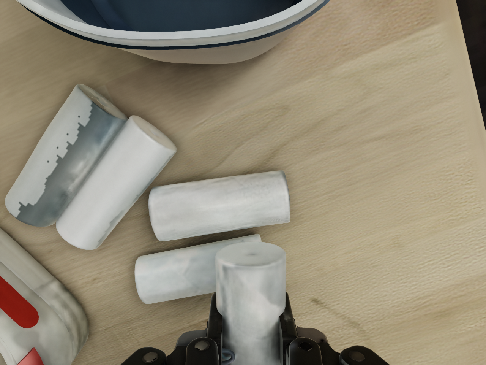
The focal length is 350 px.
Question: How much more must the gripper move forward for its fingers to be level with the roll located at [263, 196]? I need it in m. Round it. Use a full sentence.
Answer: The forward offset of the roll located at [263, 196] from the gripper's fingertips along the gripper's pointing direction is 0.03 m.

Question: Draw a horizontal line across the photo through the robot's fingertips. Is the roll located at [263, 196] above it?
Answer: Yes.

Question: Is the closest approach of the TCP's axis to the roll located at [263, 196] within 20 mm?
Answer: No

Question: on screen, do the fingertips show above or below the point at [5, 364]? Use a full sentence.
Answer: In the photo, the fingertips are above the point at [5, 364].

